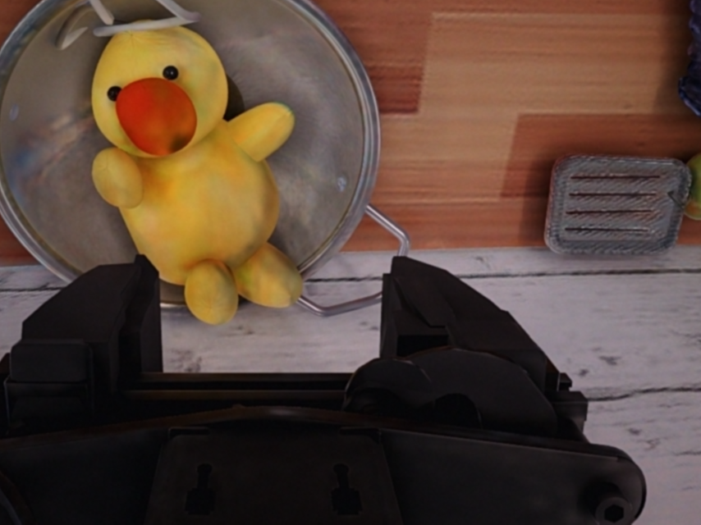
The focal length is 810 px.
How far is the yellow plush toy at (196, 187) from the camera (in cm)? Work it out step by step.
Physical span ~ 7.8 cm
Opposite edges: (182, 8), (208, 323)
Span in the image = sqrt((208 - 182)**2 + (323 - 8)**2) = 316 px
Distance from the camera = focal length * physical span / span in the image = 810 * 7.8 / 316 = 20.0 cm
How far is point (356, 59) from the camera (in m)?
0.189
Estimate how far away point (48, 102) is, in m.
0.209
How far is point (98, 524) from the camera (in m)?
0.109
